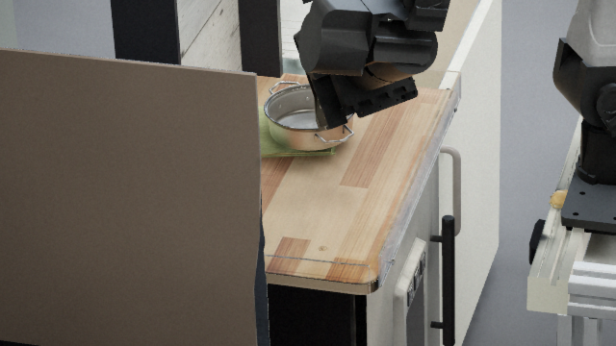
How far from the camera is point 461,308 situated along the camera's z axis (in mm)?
2805

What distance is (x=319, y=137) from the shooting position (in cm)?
227.1

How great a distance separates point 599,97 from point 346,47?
0.884ft

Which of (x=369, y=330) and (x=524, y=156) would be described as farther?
(x=524, y=156)

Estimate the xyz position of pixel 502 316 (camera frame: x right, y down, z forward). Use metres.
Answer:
(0.261, 0.193, 2.940)

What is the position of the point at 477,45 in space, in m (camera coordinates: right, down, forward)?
(0.210, -0.158, 2.712)

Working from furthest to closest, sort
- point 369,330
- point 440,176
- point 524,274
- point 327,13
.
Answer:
1. point 524,274
2. point 440,176
3. point 369,330
4. point 327,13

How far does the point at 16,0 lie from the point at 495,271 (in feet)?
3.87

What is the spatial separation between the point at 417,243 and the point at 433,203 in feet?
0.32

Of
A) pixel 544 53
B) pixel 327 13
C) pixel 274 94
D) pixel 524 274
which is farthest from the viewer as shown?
pixel 544 53

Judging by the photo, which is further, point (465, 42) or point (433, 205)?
point (465, 42)

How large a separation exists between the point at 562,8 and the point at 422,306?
1.41 metres

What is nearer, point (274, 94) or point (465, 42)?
point (274, 94)

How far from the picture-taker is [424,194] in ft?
7.85

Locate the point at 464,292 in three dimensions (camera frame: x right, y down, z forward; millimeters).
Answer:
(201, 154, 2812)

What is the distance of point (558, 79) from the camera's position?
216.9 cm

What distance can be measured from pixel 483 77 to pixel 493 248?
1.032ft

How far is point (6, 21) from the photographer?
3.21 meters

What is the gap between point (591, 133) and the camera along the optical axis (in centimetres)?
217.5

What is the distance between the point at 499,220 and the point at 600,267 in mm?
1048

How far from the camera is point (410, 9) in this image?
2.01m

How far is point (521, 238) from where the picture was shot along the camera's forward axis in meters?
3.10

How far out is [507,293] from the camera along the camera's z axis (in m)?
2.99
